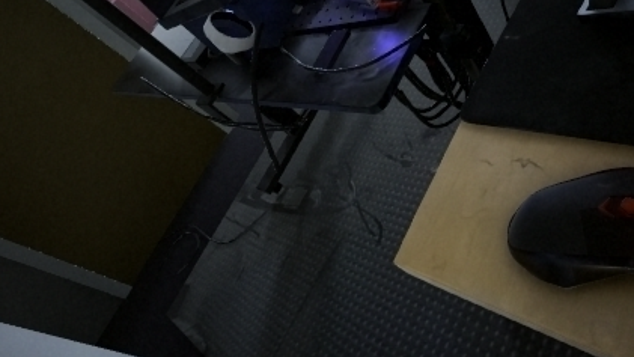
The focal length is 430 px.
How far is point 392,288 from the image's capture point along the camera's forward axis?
4.087 feet

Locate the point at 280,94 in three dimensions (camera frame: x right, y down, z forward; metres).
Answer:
(-0.058, -0.136, 0.691)

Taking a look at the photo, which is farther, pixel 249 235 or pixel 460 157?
pixel 249 235

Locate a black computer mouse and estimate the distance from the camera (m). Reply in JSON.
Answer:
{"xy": [604, 210], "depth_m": 0.237}

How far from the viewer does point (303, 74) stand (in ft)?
2.22

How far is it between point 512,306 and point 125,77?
54.15 inches

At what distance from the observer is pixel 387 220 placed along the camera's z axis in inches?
54.35

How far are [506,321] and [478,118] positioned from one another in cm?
80.0

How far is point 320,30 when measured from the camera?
0.70 meters

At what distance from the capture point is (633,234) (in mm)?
226

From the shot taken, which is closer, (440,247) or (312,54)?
(440,247)

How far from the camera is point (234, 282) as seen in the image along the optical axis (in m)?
1.73

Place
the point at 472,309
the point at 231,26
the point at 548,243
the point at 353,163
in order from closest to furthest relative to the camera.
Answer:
the point at 548,243 → the point at 231,26 → the point at 472,309 → the point at 353,163

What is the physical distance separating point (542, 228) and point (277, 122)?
1522mm

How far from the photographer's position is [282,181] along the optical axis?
186.1cm

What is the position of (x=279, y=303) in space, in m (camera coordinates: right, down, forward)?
(-0.128, 0.430, 1.508)

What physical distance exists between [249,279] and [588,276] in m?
1.52

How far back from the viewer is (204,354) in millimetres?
1626
